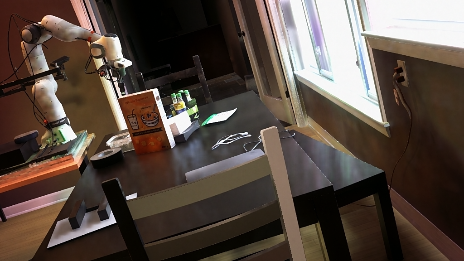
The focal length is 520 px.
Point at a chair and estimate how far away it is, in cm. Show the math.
Position in the image: (230, 177)
Opposite edges: (120, 231), (291, 193)
Apparent size = √((291 - 120)² + (231 - 193)²) = 175 px
True size ≈ 40.5 cm
Depth = focal length × true size / apparent size = 520 × 40.5 / 175 = 120.3 cm
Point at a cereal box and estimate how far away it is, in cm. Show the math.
Position in the image: (141, 107)
Opposite edges: (136, 92), (156, 151)
Apparent size = √((156 - 136)² + (151 - 92)²) = 62 px
True size ≈ 29.1 cm
Depth = focal length × true size / apparent size = 520 × 29.1 / 62 = 244.1 cm
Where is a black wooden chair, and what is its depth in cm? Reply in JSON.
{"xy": [200, 75], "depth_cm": 320.9}
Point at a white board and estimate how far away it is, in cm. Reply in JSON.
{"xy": [67, 227], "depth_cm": 177.7}
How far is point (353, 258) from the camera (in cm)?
247.4
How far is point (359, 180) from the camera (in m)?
2.227
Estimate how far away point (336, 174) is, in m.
2.357
